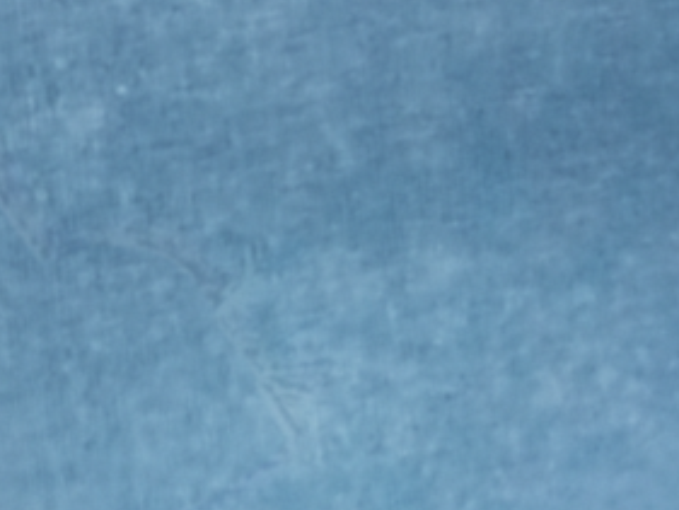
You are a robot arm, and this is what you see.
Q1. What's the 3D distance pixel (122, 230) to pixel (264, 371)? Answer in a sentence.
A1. distance from pixel (122, 230) to pixel (264, 371) is roughly 8.1 cm

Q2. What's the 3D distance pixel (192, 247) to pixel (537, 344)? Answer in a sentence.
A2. distance from pixel (192, 247) to pixel (537, 344) is roughly 14.5 cm

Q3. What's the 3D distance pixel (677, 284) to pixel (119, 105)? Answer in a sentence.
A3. distance from pixel (677, 284) to pixel (119, 105) is roughly 23.4 cm

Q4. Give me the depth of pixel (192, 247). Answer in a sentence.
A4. Along the camera's viewing axis, pixel (192, 247) is 46.0 cm out.

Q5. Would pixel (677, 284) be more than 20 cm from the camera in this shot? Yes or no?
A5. Yes

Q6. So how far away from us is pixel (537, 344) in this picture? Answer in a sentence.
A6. The camera sees pixel (537, 344) at a depth of 45.1 cm.

